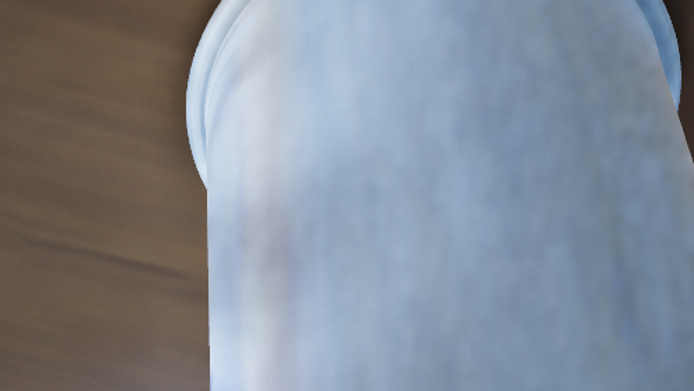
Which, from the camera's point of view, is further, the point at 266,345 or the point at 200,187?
the point at 200,187

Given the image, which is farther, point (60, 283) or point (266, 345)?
point (60, 283)

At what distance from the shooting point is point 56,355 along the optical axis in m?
0.174

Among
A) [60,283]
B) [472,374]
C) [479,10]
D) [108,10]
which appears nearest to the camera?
[472,374]

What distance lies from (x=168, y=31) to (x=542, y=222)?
68 millimetres

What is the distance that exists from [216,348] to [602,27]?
0.180 feet

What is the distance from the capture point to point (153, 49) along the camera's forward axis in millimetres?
136

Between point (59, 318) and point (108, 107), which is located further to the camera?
point (59, 318)

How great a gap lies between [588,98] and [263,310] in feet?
0.125

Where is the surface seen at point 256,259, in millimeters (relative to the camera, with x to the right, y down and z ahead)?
(-9, 6, 96)

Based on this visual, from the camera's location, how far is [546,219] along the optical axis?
0.282ft

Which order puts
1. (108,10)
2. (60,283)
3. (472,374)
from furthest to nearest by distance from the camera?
(60,283) → (108,10) → (472,374)

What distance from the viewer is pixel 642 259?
0.086m

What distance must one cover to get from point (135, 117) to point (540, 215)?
7.5 centimetres

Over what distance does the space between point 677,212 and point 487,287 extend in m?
0.025

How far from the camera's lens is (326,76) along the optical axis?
0.348 feet

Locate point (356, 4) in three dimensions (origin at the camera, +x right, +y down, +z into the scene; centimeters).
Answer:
(0.1, -2.1, 11.2)

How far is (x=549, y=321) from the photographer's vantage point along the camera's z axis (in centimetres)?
7.8

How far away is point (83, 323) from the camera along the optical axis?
16.9 cm

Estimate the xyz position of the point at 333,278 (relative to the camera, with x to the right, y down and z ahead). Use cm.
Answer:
(-0.1, 0.7, 8.7)

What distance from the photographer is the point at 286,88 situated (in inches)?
4.31

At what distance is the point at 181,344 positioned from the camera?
173mm

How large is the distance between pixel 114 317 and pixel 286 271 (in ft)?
0.280
